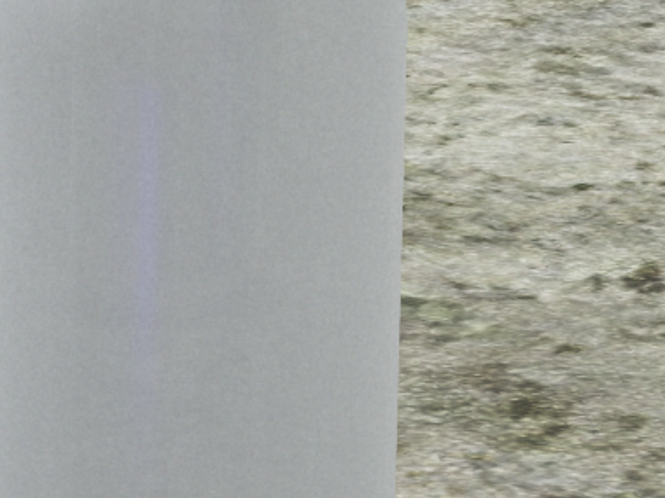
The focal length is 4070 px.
What depth does the camera see the point at (419, 77) at in inches? Round it.
Roughly 37 in.
What distance is there between the point at (427, 142) and the point at (592, 402) in inches? Round it.
Roughly 7 in.
Tell me how far it is between the point at (517, 201) and the point at (534, 366). Give it in inches. Round it.
Roughly 4 in.
